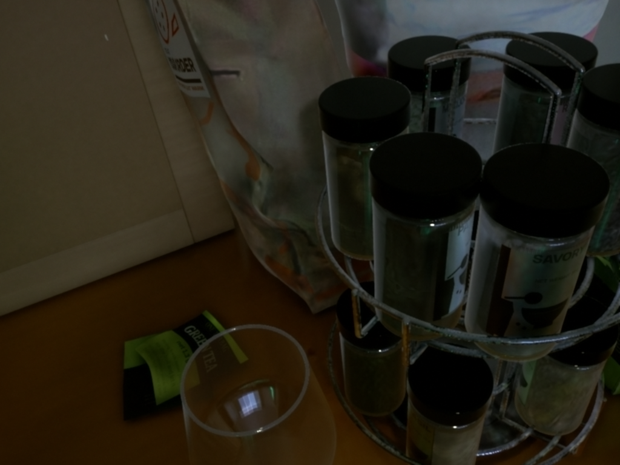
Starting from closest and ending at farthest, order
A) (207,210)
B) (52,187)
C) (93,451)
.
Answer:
(93,451) → (52,187) → (207,210)

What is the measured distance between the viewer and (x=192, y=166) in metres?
0.509

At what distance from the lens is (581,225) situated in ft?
0.648

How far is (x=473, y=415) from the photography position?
0.284m

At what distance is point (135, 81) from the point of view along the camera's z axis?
1.469 ft

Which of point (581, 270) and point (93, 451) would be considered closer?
point (581, 270)

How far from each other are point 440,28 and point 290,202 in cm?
15.4

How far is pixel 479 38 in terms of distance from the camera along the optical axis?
0.257 meters

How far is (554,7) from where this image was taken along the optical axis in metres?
0.349

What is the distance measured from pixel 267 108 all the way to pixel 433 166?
159mm

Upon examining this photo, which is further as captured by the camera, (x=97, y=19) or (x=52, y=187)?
(x=52, y=187)

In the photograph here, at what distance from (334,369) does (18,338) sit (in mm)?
280

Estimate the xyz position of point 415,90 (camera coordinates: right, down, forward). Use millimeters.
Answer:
(55, -75, 292)

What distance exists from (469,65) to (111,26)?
0.275 m

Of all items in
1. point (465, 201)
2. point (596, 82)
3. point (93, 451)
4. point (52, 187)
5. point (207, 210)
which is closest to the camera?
point (465, 201)

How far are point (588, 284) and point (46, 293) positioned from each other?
449 millimetres

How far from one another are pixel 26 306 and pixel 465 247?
0.430 metres

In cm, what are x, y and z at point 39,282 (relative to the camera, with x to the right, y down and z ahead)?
(-24.5, 4.5, 50.3)

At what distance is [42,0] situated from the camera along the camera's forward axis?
0.391 meters

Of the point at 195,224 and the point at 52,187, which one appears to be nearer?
the point at 52,187

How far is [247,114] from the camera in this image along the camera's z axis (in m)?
0.351

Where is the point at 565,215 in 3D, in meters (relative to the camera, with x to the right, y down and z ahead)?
(0.089, -0.006, 0.193)

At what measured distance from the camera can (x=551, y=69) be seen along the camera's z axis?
0.273 meters
